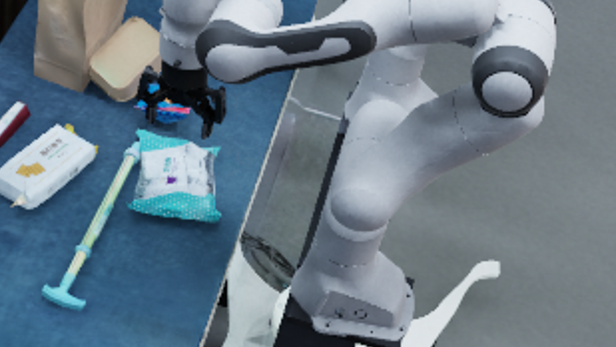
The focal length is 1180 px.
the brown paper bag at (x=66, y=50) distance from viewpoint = 8 feet
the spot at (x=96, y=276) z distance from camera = 7 feet
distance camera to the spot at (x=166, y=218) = 7 feet
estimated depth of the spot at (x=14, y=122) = 7 feet
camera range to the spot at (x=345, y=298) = 7 feet
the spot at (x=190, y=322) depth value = 7 feet
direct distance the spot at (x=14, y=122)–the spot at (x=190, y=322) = 2 feet
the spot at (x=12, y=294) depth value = 7 feet
